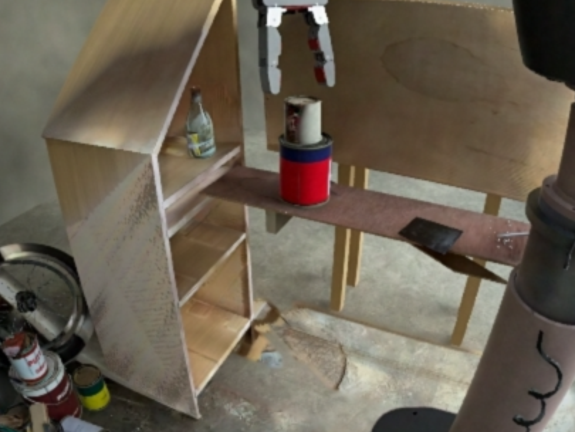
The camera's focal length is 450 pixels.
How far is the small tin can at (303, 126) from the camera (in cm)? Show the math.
True span ≈ 7.5 cm
Edges: (303, 105), (303, 144)
Span in the image = 144 - 105 = 39 px
Depth = focal length · true span / span in the image = 450 · 7.5 / 39 = 86.5 cm
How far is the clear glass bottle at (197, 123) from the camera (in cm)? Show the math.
True span ≈ 18.9 cm
Edges: (193, 85), (202, 157)
Span in the image = √((202 - 193)² + (157 - 85)²) = 73 px
Depth = focal length · true span / span in the image = 450 · 18.9 / 73 = 116.5 cm
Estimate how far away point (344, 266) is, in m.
1.616
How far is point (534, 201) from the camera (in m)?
0.472
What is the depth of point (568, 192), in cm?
41.4
